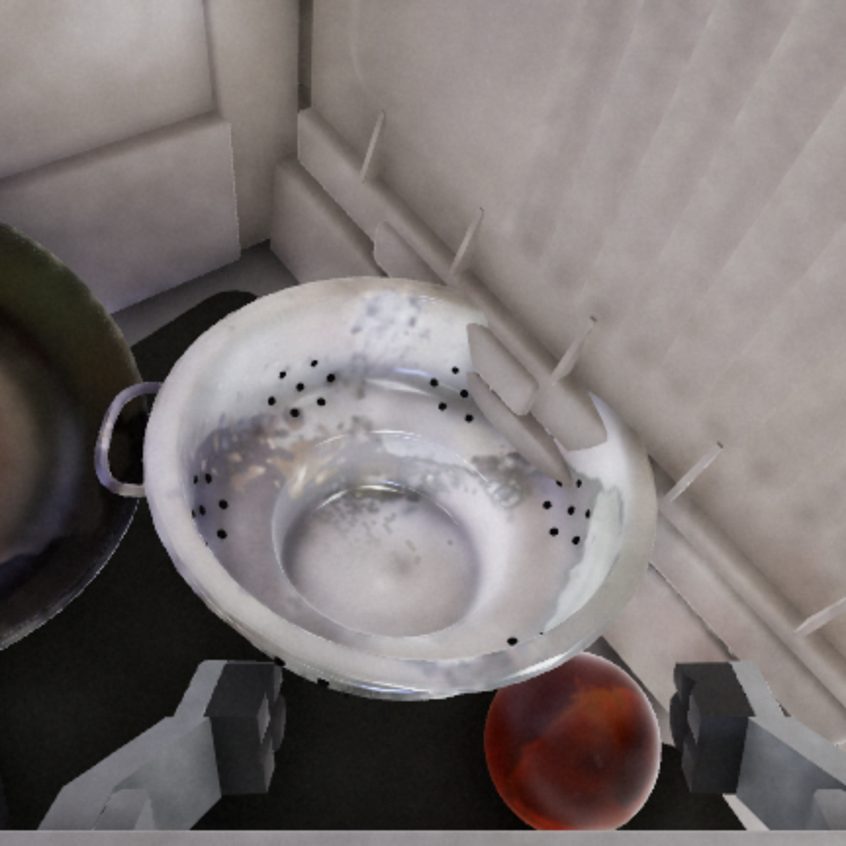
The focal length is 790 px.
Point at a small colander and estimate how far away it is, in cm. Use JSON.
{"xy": [384, 459], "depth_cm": 20.4}
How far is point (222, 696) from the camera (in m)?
0.141
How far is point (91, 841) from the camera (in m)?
0.103
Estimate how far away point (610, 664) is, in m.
0.171
